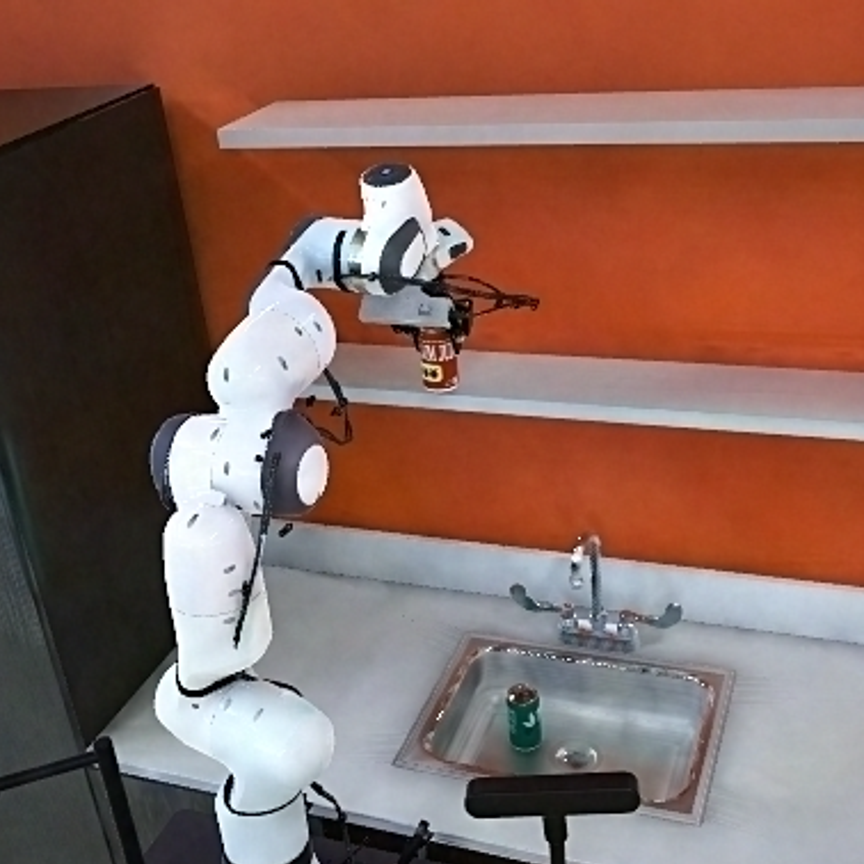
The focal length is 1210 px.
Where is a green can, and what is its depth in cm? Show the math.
Pixel: (524, 702)
Endpoints: (521, 683), (526, 749)
Span in the image = sqrt((526 - 521)^2 + (749 - 683)^2) = 66 px
Actual span: about 11.2 cm
Depth = focal length * actual span / span in the image = 1210 * 11.2 / 66 = 205.3 cm
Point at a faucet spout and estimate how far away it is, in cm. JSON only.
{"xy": [579, 556], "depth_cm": 199.7}
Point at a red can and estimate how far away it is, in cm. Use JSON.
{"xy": [440, 373], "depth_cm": 187.2}
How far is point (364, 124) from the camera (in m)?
1.791
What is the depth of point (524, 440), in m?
2.153
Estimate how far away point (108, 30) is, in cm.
209.1
